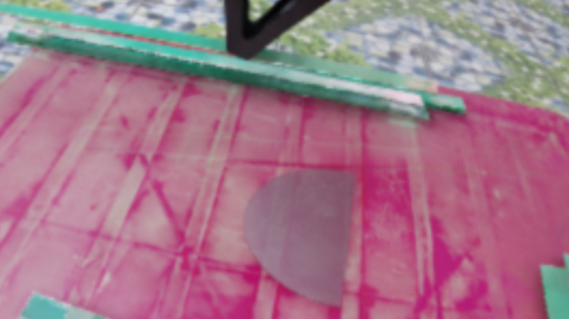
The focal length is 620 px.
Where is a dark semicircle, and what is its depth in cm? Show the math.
Pixel: (283, 225)
Edges: (243, 228), (349, 239)
Apparent span = √((349 - 243)² + (239 - 228)²) = 107 px
Real span ≈ 5.3 cm
Distance = focal length · real span / apparent span = 620 · 5.3 / 107 = 30.7 cm
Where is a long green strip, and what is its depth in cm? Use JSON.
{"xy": [106, 24], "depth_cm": 37.4}
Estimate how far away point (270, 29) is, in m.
0.339
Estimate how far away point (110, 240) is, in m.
0.285
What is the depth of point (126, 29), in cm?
37.2
